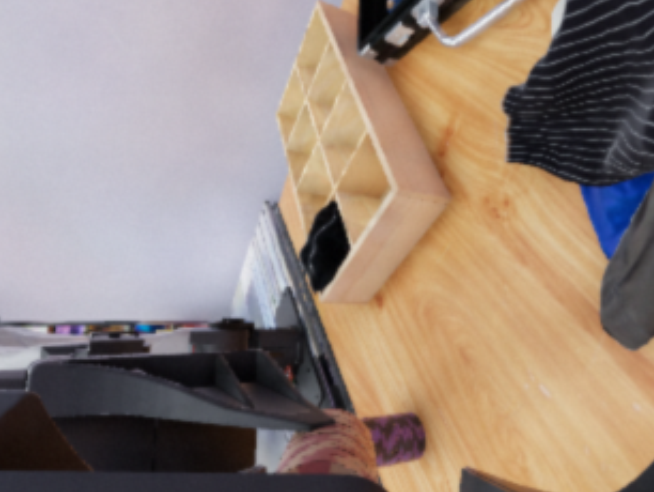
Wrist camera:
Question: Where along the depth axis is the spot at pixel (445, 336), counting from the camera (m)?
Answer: 0.331

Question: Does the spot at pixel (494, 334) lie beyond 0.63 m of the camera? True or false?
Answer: False.

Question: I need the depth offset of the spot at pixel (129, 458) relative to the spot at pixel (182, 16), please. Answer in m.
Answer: -0.402

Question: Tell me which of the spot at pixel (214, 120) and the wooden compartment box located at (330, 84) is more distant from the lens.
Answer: spot at pixel (214, 120)

